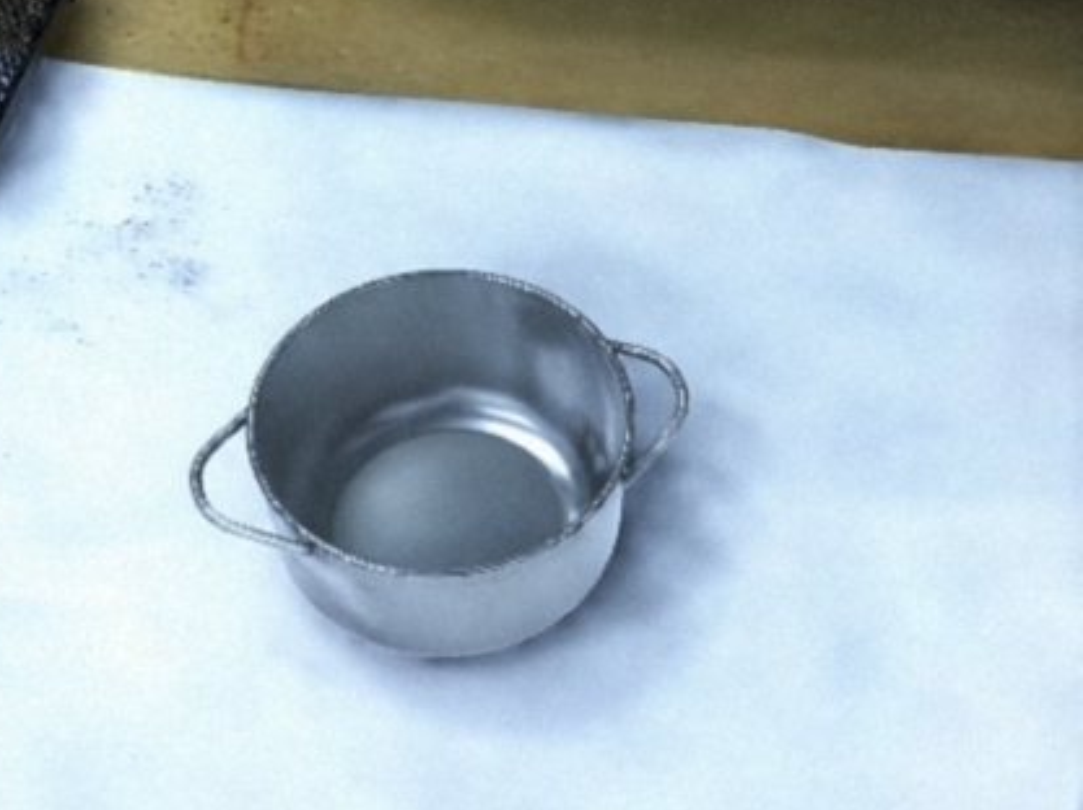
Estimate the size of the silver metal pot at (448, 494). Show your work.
True span ≈ 12.7 cm
Opposite edges: (265, 361), (612, 552)
Apparent span = √((612 − 265)² + (552 − 361)²) = 396 px
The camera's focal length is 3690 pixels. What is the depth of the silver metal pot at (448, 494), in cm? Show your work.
Depth = focal length × true span / apparent span = 3690 × 12.7 / 396 = 118.3 cm
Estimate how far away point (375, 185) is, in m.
1.300
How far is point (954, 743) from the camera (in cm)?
114.1
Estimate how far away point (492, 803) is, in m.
1.142
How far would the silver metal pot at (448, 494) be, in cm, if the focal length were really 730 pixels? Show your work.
Depth = focal length × true span / apparent span = 730 × 12.7 / 396 = 23.4 cm
